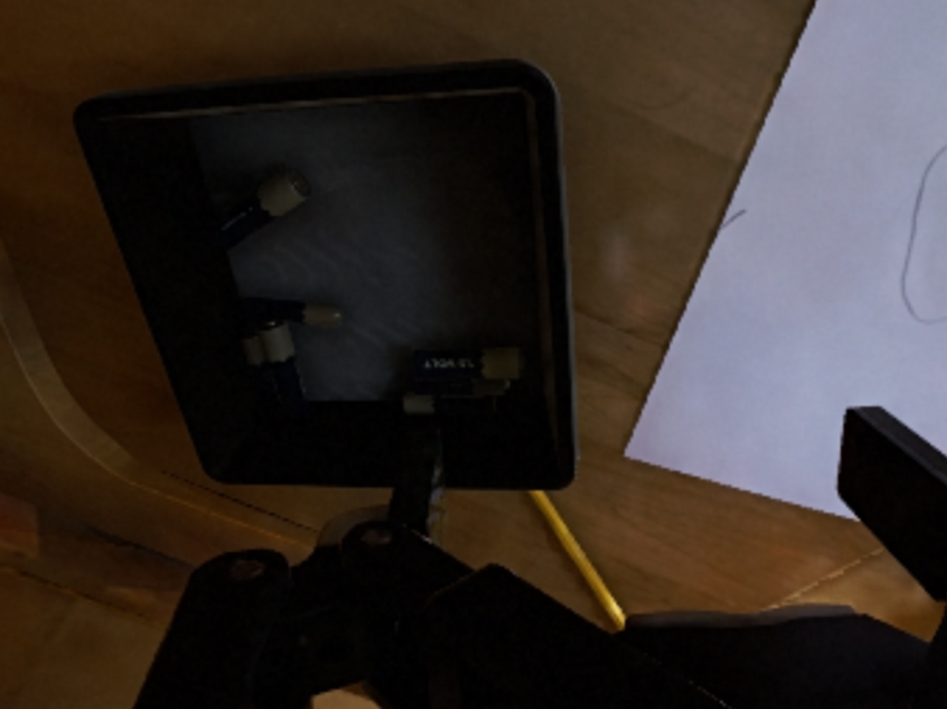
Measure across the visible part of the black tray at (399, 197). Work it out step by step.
Actual size ≈ 16.9 cm
Edge pixels: (137, 296), (570, 271)
Size in pixels = sqrt((570 - 137)^2 + (296 - 271)^2) = 434 px
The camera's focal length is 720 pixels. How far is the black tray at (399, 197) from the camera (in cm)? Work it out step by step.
Depth = focal length * actual size / size in pixels = 720 * 16.9 / 434 = 28.0 cm
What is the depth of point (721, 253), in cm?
29.1
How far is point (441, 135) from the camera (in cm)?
28.2
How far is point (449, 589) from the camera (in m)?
0.09
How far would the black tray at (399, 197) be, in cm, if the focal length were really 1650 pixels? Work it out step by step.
Depth = focal length * actual size / size in pixels = 1650 * 16.9 / 434 = 64.3 cm
